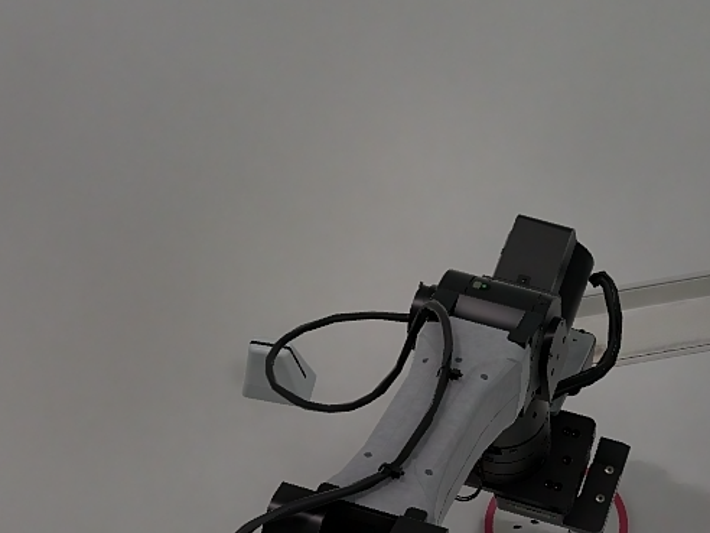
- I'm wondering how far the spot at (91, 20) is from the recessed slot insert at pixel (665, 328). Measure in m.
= 0.53
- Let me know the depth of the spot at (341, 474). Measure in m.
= 1.35
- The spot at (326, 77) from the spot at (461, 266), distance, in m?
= 0.20
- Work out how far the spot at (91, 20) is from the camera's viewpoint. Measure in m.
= 2.07
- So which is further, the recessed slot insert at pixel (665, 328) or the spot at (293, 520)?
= recessed slot insert at pixel (665, 328)
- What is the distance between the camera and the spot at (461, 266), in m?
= 1.91
